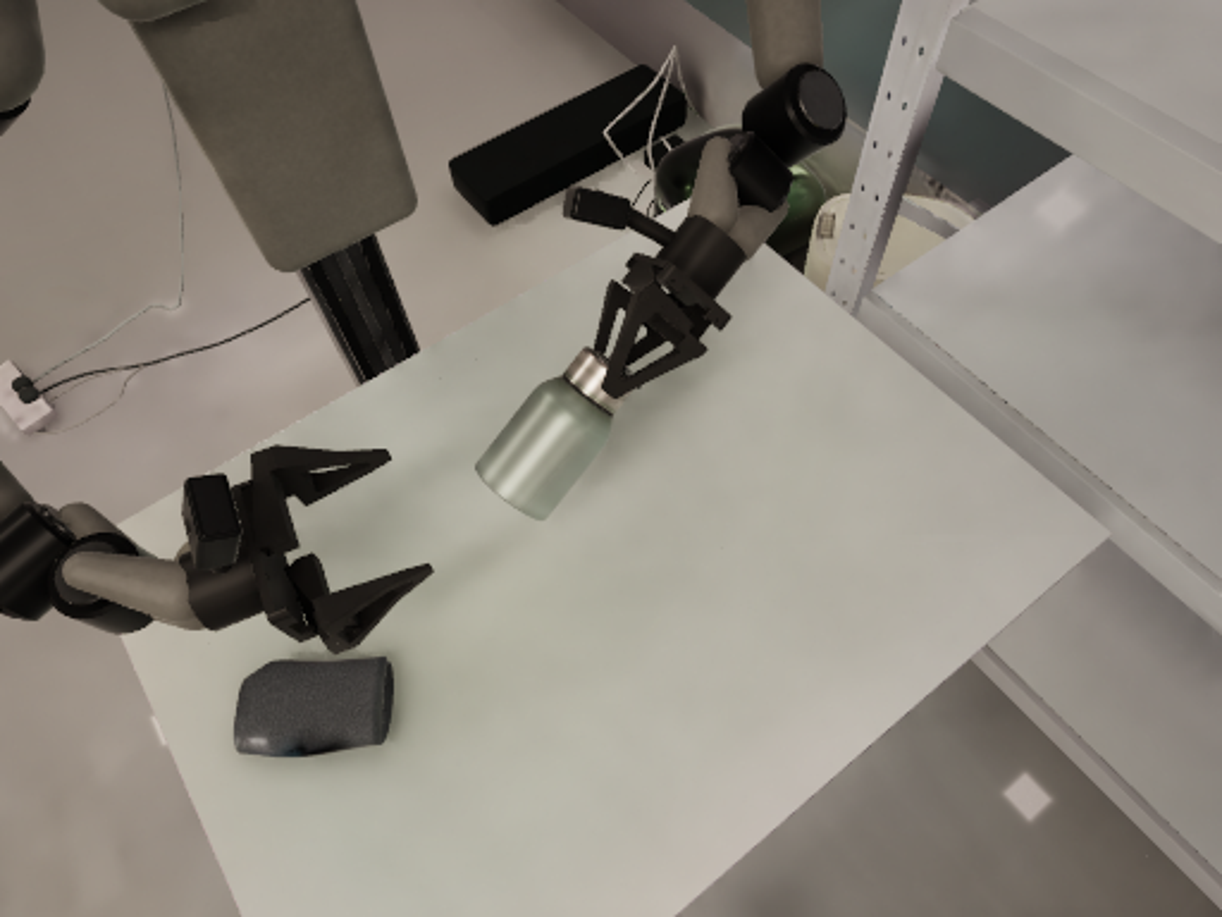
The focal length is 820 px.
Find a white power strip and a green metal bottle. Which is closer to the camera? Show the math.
White power strip: pixel (32, 407), depth ≈ 183.3 cm
Green metal bottle: pixel (559, 438), depth ≈ 61.0 cm
Comparison: 61.0 < 183.3
Closer: green metal bottle
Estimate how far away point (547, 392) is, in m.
0.62
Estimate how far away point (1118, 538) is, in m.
0.93
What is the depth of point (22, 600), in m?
0.53
